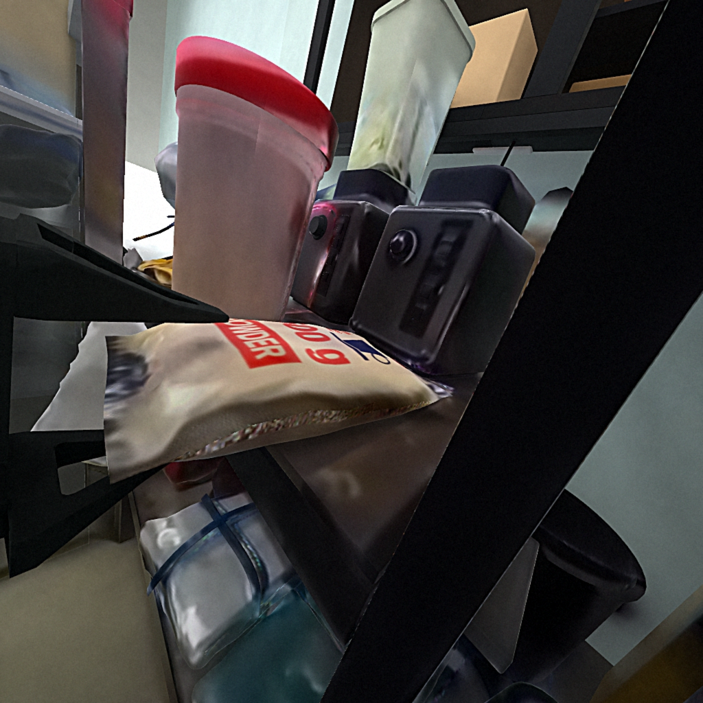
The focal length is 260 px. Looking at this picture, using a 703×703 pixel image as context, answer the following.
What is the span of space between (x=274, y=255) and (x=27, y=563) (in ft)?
0.893

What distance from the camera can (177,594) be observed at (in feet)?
1.114

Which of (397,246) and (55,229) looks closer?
(55,229)

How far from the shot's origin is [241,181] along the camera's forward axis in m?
0.250

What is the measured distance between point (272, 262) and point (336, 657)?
51.0 cm

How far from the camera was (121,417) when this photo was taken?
107mm

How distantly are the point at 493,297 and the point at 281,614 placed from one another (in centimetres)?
53.0

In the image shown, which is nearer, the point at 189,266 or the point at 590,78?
the point at 189,266

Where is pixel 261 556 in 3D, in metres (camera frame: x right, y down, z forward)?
(-0.136, 0.312, 0.402)

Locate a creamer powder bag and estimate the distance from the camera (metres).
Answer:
[246, 393], 0.128 metres

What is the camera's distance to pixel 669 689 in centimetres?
27.9

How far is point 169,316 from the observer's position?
0.112 metres

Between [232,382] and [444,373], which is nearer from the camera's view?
[232,382]

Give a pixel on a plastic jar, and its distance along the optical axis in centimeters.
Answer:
[221,255], 27.2 centimeters

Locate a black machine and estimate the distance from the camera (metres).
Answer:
[449,257], 0.317 metres

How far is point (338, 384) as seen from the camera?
0.547 feet

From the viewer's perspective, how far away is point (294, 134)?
0.825 ft

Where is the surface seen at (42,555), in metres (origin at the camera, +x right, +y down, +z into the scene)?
(-0.122, 0.081, 0.105)

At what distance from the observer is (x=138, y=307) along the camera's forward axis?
0.099 meters

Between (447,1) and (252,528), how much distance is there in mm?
843
